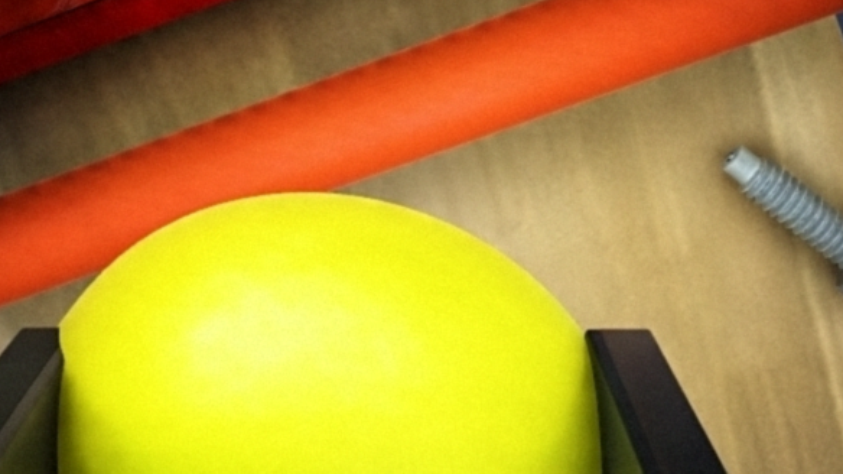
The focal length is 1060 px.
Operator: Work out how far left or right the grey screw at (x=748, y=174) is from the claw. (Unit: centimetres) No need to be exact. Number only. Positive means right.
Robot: 9
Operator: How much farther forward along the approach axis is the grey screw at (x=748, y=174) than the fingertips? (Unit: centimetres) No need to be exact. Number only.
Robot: 14
